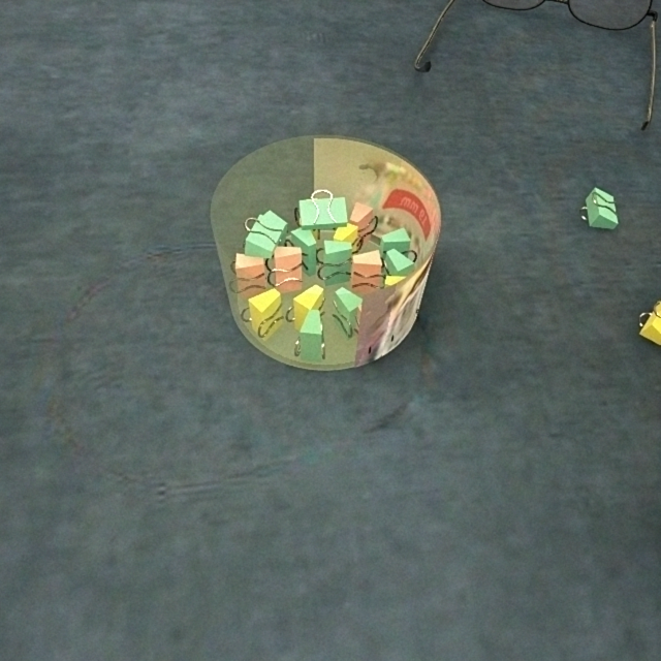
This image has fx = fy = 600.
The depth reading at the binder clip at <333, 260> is 274 mm.
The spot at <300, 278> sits 279 mm from the camera.
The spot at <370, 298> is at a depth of 221 mm.
